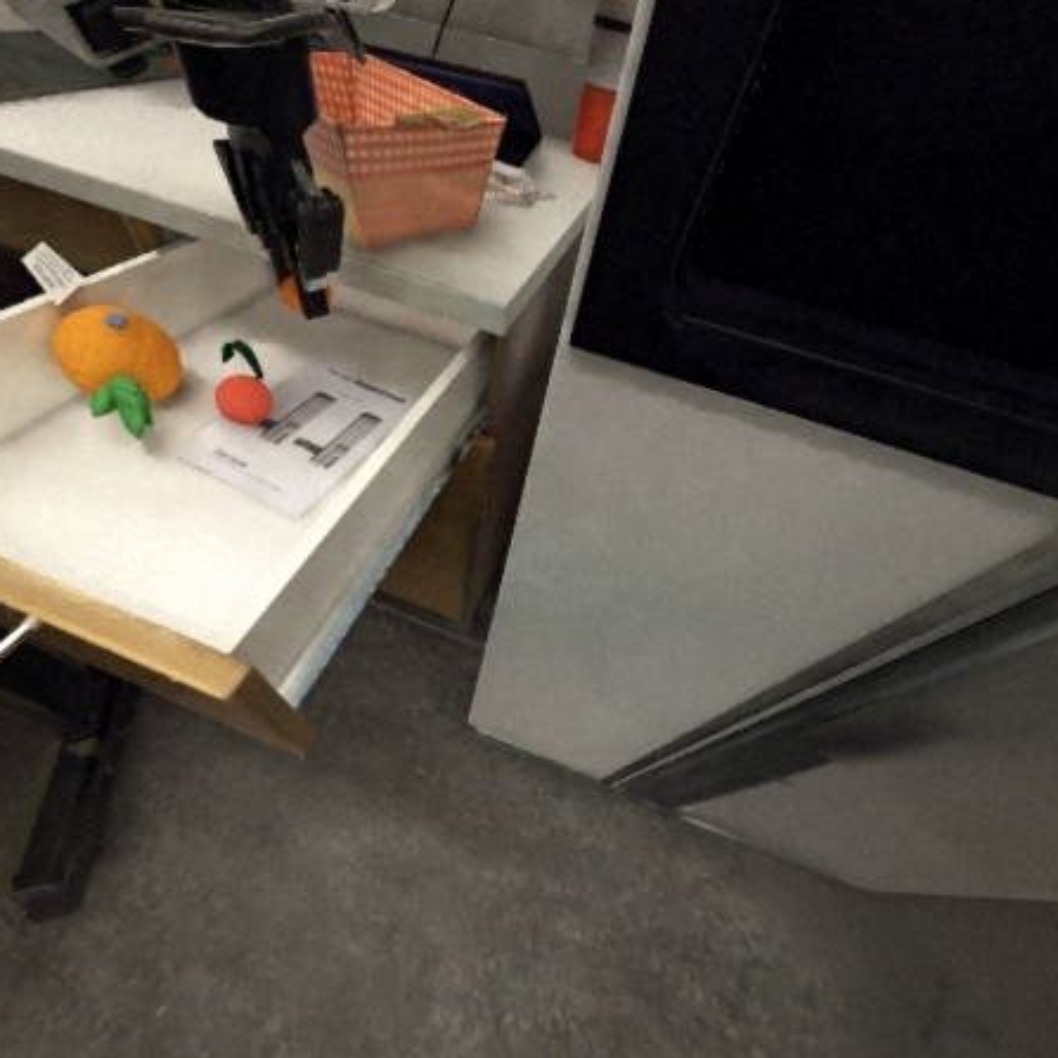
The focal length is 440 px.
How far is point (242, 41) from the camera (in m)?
0.178
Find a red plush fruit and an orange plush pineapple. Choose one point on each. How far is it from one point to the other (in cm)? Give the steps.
Red plush fruit: at (235, 403), depth ≈ 44.5 cm
Orange plush pineapple: at (100, 358), depth ≈ 41.8 cm
Offset in the image plane ≈ 11.6 cm
Depth offset = 44.5 - 41.8 = 2.7 cm
Total distance = sqrt(offset in the image plane^2 + depth offset^2) = sqrt(11.6^2 + 2.7^2) = 11.9 cm
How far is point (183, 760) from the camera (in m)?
0.874
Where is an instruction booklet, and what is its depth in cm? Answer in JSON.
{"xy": [275, 455], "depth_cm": 45.8}
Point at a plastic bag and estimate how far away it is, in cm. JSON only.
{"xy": [519, 190], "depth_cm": 52.3}
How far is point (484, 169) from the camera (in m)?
0.450
